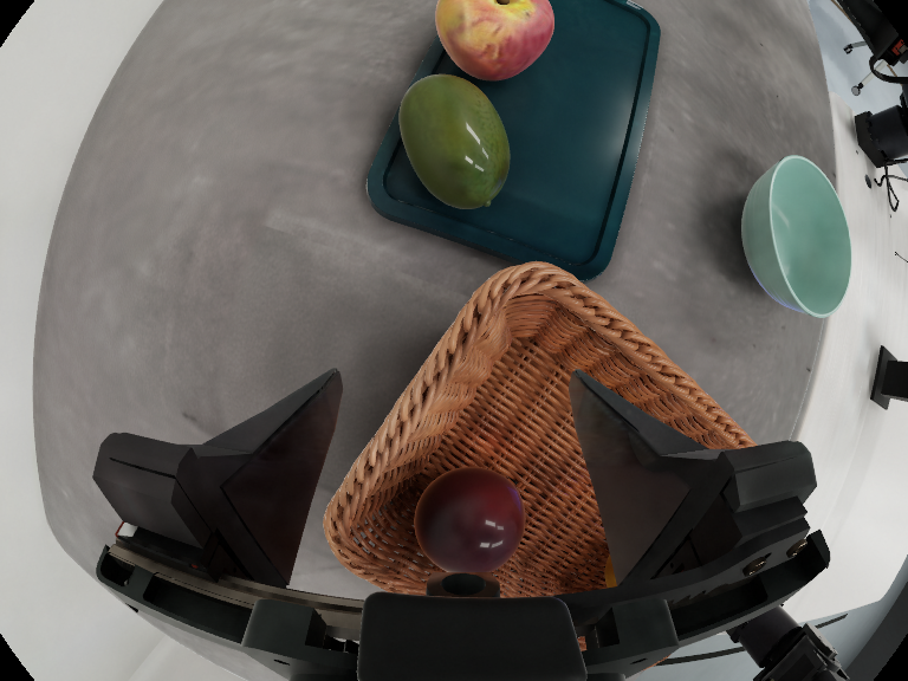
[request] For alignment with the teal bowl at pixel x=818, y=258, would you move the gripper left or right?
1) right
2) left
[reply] 1
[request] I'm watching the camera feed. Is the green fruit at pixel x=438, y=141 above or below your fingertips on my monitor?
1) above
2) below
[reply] 1
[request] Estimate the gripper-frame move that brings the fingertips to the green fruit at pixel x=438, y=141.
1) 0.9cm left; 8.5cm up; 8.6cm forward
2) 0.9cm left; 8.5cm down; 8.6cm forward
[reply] 1
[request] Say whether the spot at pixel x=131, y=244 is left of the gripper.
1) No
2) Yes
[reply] 2
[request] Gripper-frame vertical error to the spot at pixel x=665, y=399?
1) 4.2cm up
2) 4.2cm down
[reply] 2
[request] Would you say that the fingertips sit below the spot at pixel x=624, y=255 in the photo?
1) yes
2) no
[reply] 1
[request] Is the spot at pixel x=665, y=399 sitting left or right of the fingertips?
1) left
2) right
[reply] 2
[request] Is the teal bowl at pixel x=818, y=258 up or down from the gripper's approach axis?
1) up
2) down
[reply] 1
